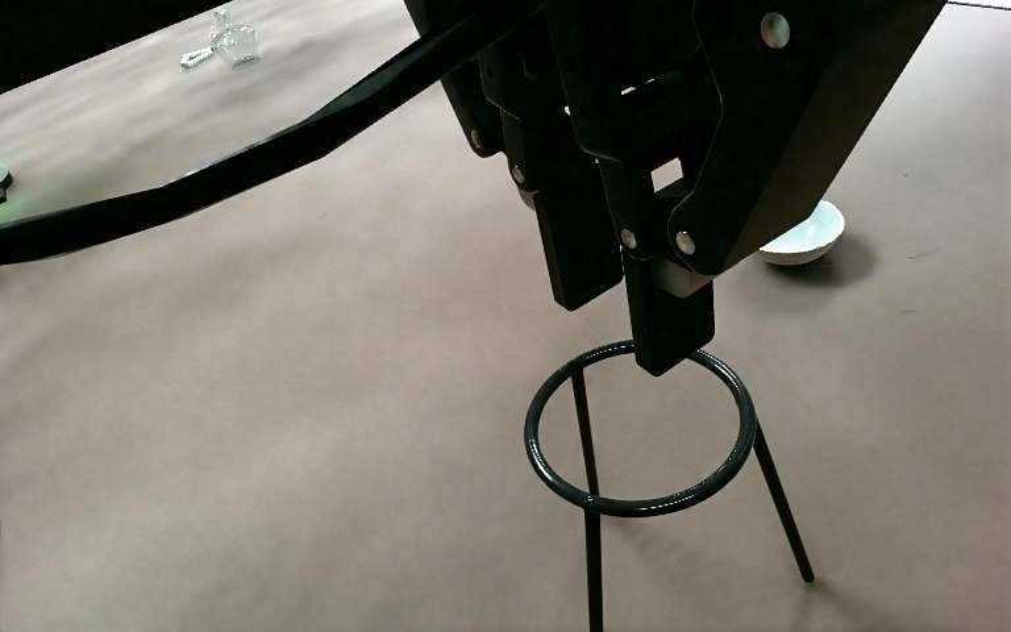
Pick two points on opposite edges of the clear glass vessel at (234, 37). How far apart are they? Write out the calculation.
Physical size: about 7.1 cm
Edge pixels: (216, 53), (248, 26)
Apparent size = sqrt((248 - 216)^2 + (53 - 26)^2) = 42 px
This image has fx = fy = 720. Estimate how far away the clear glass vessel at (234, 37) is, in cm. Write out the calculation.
Depth = focal length * physical size / apparent size = 720 * 7.1 / 42 = 121.7 cm
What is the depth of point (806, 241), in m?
0.51
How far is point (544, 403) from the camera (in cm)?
27.6
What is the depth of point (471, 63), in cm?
19.7
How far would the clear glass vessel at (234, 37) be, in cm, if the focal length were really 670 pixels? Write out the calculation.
Depth = focal length * physical size / apparent size = 670 * 7.1 / 42 = 113.3 cm
